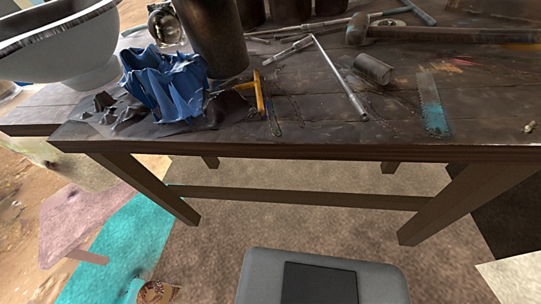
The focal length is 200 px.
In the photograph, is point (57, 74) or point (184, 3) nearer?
point (184, 3)

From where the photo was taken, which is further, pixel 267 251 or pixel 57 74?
pixel 267 251

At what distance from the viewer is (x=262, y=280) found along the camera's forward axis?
1.893ft

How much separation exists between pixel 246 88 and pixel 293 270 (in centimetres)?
51.9

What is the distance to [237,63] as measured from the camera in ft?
1.170

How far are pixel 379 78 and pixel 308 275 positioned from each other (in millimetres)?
533

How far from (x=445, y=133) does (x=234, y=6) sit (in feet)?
1.096

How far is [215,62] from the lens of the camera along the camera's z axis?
34.2 cm

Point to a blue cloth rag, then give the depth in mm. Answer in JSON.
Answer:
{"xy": [162, 86], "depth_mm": 297}

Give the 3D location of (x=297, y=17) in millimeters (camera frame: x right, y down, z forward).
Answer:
(62, -310, 459)

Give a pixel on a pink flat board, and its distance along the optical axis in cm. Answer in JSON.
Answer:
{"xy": [69, 205], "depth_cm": 81.9}

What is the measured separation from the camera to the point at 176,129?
289 mm

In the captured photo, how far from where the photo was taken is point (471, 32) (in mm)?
310

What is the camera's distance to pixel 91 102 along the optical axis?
15.05 inches

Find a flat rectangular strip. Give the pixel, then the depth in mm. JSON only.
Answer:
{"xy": [437, 119], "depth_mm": 234}

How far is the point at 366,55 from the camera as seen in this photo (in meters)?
0.301

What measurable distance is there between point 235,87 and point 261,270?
0.528 metres

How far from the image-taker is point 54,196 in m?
0.864

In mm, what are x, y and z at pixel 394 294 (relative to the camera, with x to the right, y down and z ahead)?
(318, 366, 515)

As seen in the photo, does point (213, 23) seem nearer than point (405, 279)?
Yes
